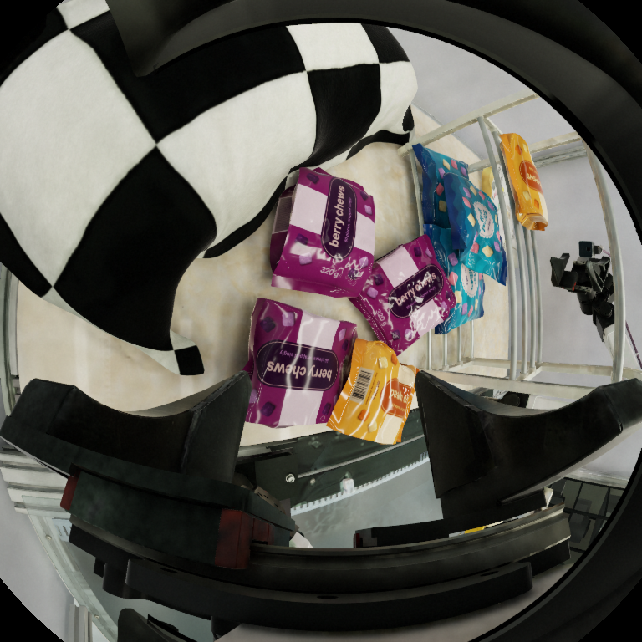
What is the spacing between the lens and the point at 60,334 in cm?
21.4

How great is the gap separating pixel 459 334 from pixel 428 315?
168 mm

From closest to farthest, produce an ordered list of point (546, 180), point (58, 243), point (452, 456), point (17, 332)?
point (452, 456) < point (58, 243) < point (17, 332) < point (546, 180)

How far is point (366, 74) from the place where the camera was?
247 millimetres

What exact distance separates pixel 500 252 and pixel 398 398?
1.120 ft

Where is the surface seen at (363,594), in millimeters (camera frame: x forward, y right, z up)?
(22, 5, -32)

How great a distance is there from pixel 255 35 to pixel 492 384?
1.638 ft

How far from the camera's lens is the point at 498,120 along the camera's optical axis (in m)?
0.548

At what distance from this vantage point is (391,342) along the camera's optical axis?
41.8cm

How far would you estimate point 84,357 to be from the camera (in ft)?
0.755

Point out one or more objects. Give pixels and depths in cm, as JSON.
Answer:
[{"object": "blue candy bag", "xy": [460, 192], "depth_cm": 41.8}, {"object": "orange candy bag", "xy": [361, 413], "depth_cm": 34.5}, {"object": "purple candy bag", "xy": [303, 236], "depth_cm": 30.9}]

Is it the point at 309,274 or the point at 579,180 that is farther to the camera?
the point at 579,180

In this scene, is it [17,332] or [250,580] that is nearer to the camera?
[250,580]

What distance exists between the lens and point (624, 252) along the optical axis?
0.465 m

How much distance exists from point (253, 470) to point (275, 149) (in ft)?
1.174

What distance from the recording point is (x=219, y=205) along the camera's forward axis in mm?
195

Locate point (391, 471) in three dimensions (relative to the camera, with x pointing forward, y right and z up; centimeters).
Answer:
(46.7, 13.2, -28.2)

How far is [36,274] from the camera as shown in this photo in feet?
0.433
